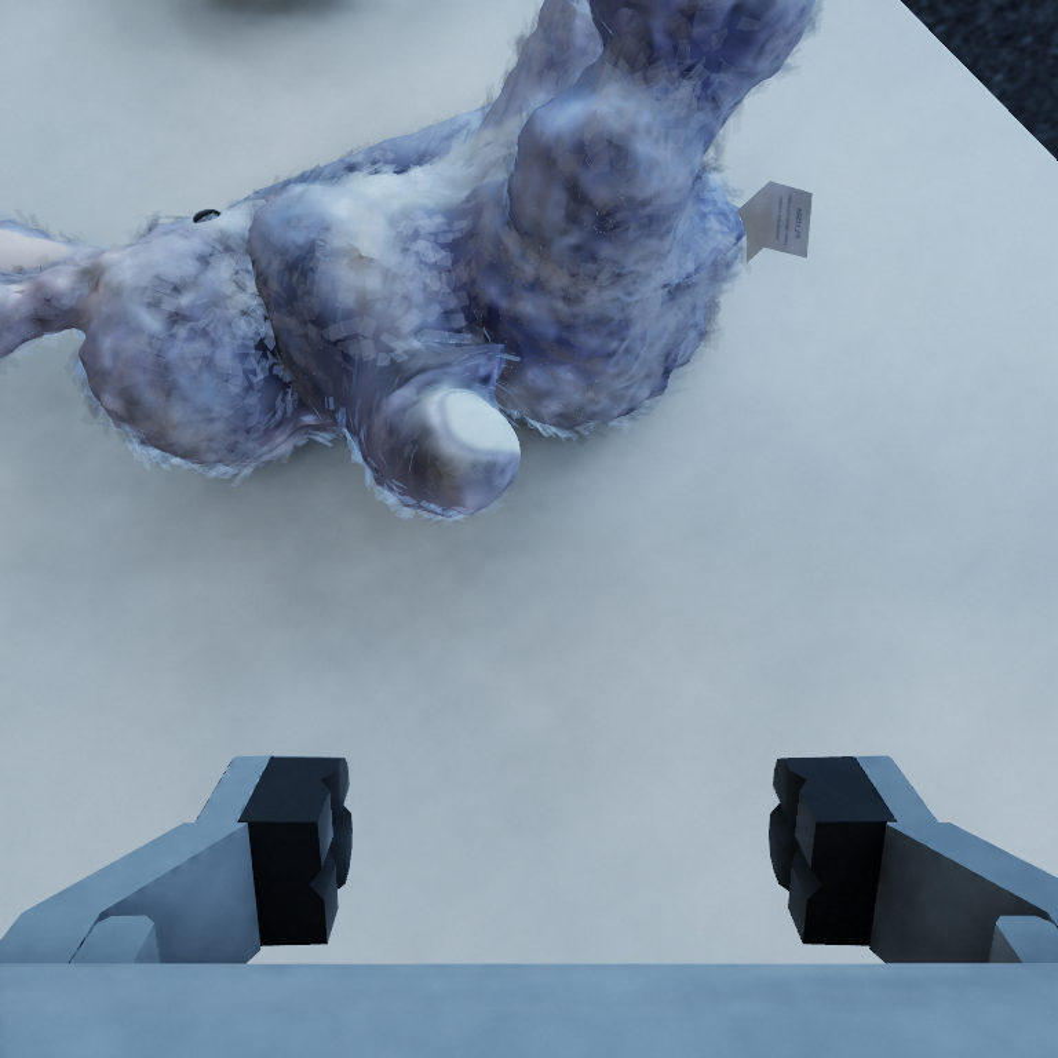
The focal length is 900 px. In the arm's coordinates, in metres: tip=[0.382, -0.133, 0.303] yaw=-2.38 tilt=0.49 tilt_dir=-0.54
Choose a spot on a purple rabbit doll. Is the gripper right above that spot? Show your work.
Purple rabbit doll: pixel (612, 146)
Where the gripper would land: (619, 723)
Offset right in the picture ≈ 0.006 m
Offset up in the picture ≈ 0.150 m
Picture right, in the arm's axes = (cos(yaw), sin(yaw)) = (cos(-2.38), sin(-2.38)) = (-0.724, -0.690)
Picture up, in the arm's axes = (-sin(yaw), cos(yaw)) = (0.690, -0.724)
Move = offset right × picture right + offset up × picture up = 0.006 × (-0.724, -0.690) + 0.150 × (0.690, -0.724) = (0.099, -0.113) m
New position = tip + move = (0.382, -0.133) + (0.099, -0.113) = (0.481, -0.246) m
Distance to move = √(0.099² + (-0.113)²) = 0.150 m
Lined up (within 0.02 m)? 0.150 ≥ 0.02, so no
